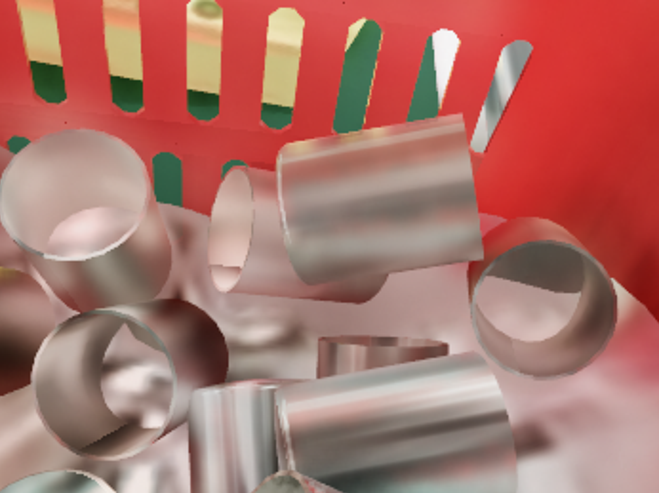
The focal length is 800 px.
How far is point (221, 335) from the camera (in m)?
0.162
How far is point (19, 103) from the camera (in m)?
0.153
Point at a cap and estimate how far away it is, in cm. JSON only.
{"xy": [134, 271], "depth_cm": 14.7}
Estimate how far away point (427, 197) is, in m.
0.127
